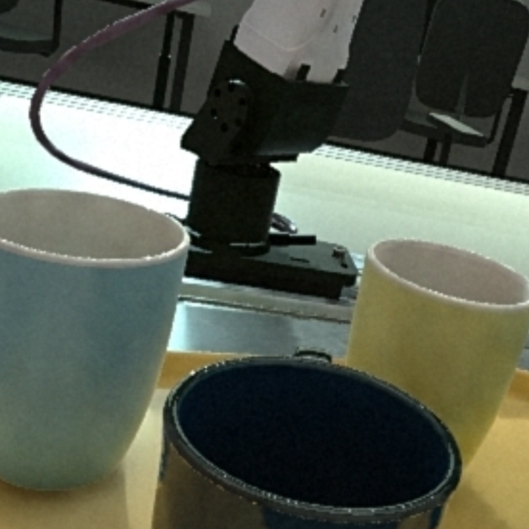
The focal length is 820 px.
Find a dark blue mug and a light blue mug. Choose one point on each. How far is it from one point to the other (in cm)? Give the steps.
Dark blue mug: pixel (311, 480), depth ≈ 30.0 cm
Light blue mug: pixel (50, 386), depth ≈ 29.4 cm
Difference in the image plane ≈ 10.0 cm
Depth difference = 30.0 - 29.4 = 0.6 cm
Straight-line distance = √(difference in the image plane² + depth difference²) = √(10.0² + 0.6²) = 10.0 cm
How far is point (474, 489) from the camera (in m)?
0.40
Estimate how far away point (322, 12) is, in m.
0.51
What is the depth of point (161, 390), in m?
0.42
